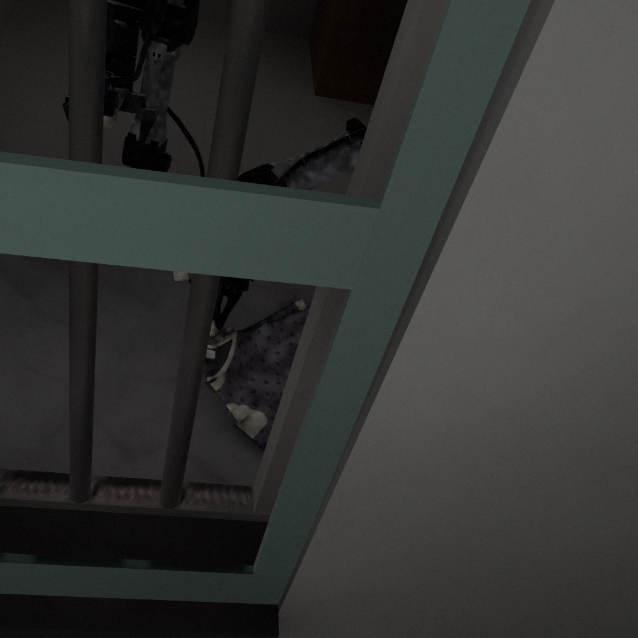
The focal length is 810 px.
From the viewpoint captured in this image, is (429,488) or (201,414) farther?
(201,414)

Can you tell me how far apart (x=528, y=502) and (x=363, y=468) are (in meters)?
0.17

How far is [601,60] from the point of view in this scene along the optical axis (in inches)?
16.78

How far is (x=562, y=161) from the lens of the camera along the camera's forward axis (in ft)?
1.55

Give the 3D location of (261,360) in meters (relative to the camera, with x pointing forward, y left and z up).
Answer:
(1.433, 0.102, -0.073)

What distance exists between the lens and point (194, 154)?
10.080 feet

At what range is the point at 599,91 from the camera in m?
0.44

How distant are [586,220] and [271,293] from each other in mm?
1107

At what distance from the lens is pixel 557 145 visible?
46.4cm

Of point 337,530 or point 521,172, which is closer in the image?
point 521,172

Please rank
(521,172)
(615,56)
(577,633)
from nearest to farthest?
(615,56)
(521,172)
(577,633)

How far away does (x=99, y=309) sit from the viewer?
4.763ft

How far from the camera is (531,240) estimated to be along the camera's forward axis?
0.52 metres

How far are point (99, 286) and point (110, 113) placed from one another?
1.364 ft

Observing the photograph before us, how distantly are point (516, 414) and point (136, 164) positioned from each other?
1.12m

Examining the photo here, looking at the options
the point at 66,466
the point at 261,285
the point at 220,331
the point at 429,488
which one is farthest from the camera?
the point at 261,285

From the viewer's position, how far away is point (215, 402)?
1.37 meters

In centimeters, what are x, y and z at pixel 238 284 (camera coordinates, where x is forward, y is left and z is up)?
(135.1, 13.5, 5.8)

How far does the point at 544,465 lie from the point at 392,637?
1.242 ft

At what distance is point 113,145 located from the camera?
3.00 metres

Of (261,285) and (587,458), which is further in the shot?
(261,285)

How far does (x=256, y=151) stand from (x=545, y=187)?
2.78m

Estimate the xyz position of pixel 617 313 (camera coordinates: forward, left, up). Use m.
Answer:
(0.571, -0.211, 0.004)
